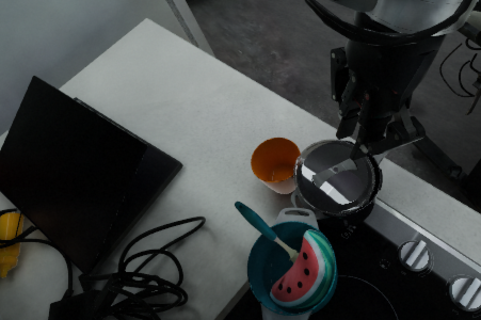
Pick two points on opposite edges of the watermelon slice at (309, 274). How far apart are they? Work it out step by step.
Real span ≈ 9.8 cm
Edge pixels: (289, 308), (328, 243)
Span in the image = √((328 - 289)² + (308 - 243)²) = 76 px
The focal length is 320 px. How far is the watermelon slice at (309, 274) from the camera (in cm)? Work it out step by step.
Depth = focal length · real span / span in the image = 320 · 9.8 / 76 = 41.3 cm
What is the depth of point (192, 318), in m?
0.469
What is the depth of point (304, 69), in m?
1.850
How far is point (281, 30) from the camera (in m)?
2.050
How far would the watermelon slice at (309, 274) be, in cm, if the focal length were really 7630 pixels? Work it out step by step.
Depth = focal length · real span / span in the image = 7630 · 9.8 / 76 = 983.9 cm
